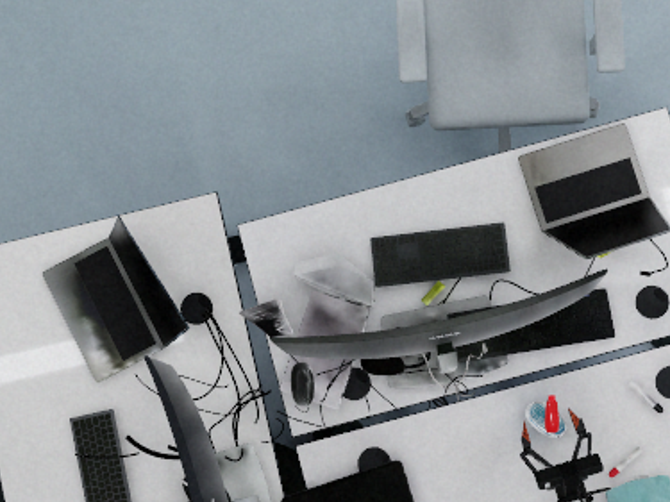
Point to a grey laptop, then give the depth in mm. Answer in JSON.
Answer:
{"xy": [120, 311], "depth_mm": 3989}

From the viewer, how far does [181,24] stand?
190.96 inches

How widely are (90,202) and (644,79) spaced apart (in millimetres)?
1877

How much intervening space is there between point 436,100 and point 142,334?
1.123 metres

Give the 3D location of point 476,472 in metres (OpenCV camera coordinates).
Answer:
(0.379, 0.595, 3.809)

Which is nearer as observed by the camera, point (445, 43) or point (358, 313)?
point (358, 313)

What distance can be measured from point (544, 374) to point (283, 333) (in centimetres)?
113.4

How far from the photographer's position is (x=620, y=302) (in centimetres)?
383.5

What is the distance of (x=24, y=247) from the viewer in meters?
4.048

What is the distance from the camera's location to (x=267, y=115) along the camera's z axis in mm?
4784

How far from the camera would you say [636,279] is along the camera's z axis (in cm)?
384.0

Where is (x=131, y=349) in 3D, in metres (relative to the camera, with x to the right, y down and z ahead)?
(-0.566, 0.273, 3.972)

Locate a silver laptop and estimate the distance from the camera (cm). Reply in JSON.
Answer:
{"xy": [586, 200], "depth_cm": 386.6}

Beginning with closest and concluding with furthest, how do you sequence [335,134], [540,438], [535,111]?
[540,438]
[535,111]
[335,134]

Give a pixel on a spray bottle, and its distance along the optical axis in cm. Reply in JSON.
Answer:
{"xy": [551, 415], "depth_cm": 354.7}

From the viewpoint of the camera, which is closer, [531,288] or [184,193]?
[531,288]

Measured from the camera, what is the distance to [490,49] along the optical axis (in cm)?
428.6

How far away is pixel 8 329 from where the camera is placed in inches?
158.21

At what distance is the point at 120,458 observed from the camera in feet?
12.887

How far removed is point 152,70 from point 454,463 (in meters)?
1.815
